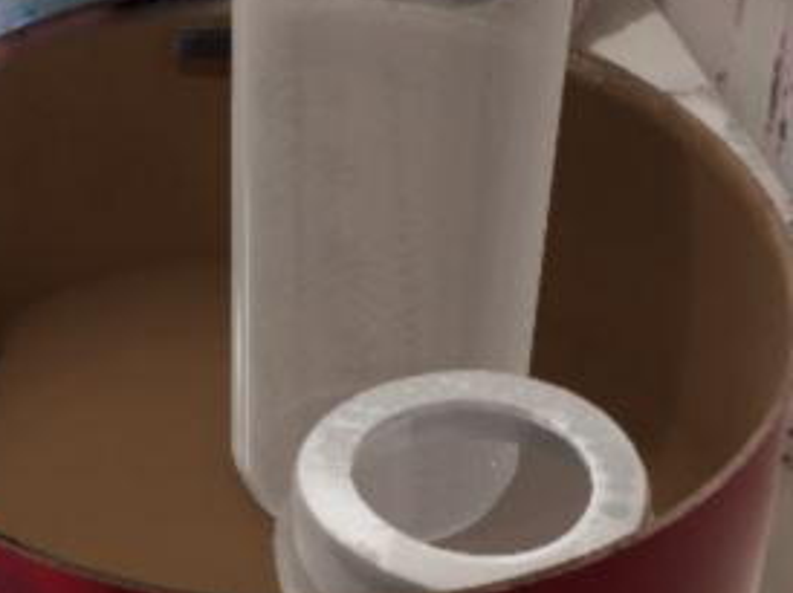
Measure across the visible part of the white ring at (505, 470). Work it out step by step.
Physical span ≈ 6.1 cm
Edge pixels: (295, 506), (633, 449)
Span in the image = √((633 − 295)² + (506 − 449)²) = 343 px
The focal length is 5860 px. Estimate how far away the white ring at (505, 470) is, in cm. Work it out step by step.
Distance = focal length × physical span / span in the image = 5860 × 6.1 / 343 = 104.2 cm
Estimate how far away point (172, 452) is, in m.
1.13
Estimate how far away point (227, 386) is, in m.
1.14
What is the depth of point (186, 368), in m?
1.15
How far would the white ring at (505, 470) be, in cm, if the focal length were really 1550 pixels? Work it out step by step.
Distance = focal length × physical span / span in the image = 1550 × 6.1 / 343 = 27.6 cm
